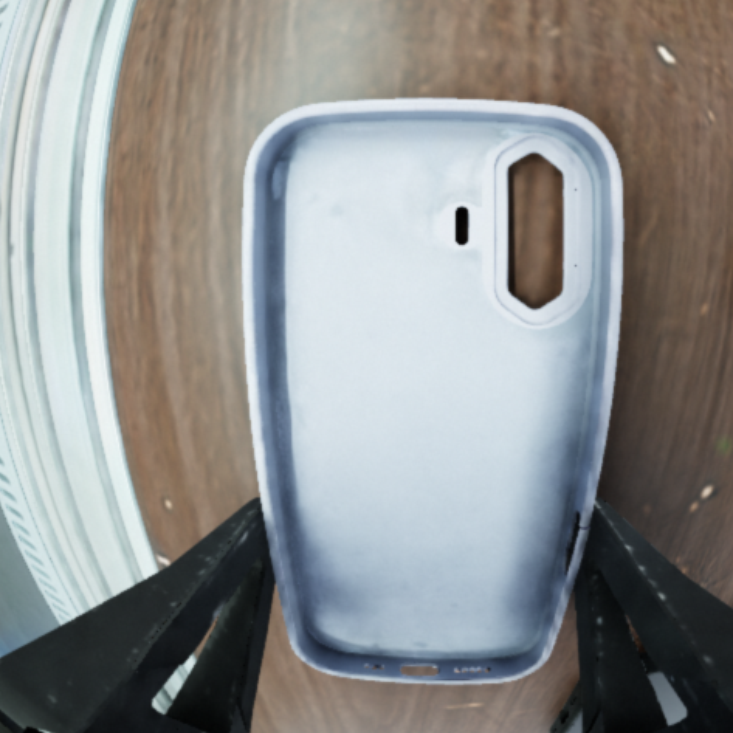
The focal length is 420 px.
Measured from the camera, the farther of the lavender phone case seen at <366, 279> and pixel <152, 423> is pixel <152, 423>.
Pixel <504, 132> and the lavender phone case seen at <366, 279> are 4.3 centimeters apart.
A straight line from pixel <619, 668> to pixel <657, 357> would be 7.6 centimeters long.
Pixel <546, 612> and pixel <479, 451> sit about 5.9 centimeters from each other.
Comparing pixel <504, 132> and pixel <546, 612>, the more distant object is pixel <546, 612>.
